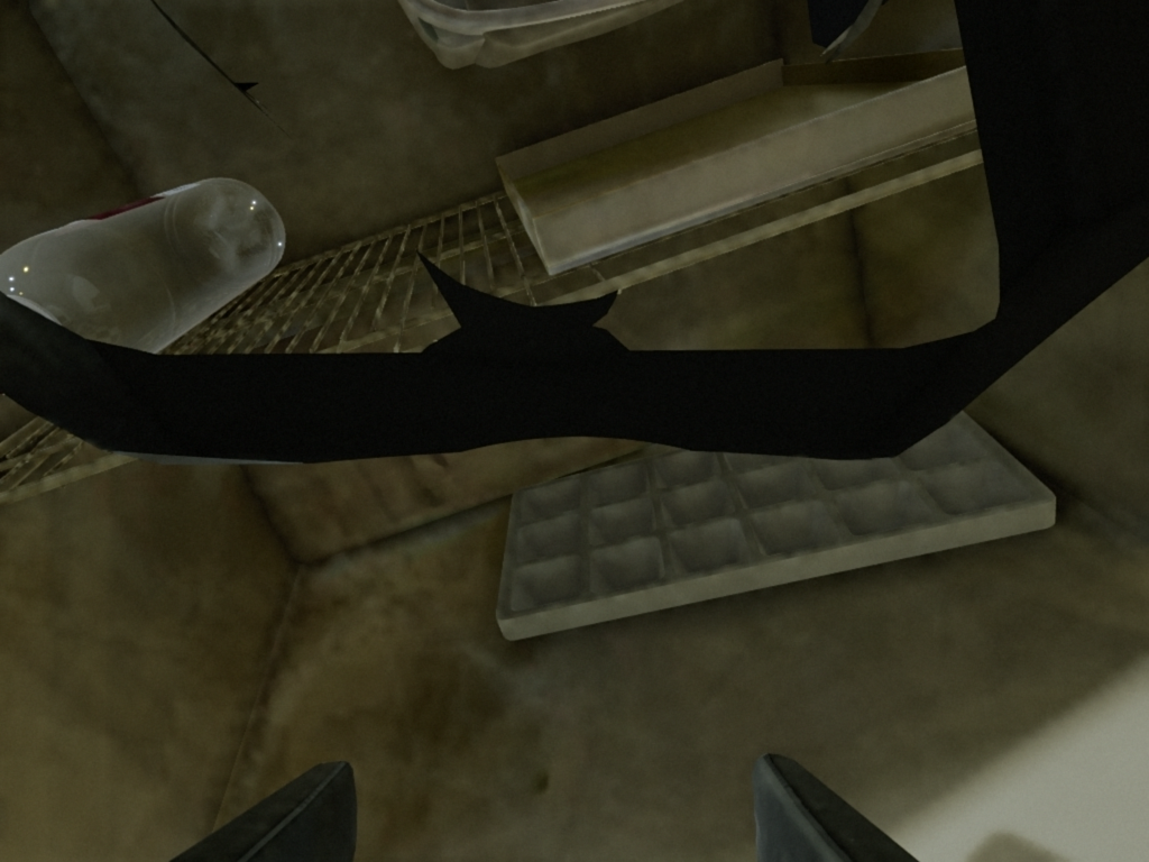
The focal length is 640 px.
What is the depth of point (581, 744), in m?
0.260
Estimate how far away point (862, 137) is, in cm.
19.7
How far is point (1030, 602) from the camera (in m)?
0.256
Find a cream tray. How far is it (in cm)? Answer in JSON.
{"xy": [590, 189], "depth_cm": 28.9}
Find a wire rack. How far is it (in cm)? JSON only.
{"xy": [806, 217], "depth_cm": 16.8}
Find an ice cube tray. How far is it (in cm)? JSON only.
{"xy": [669, 496], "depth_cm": 34.9}
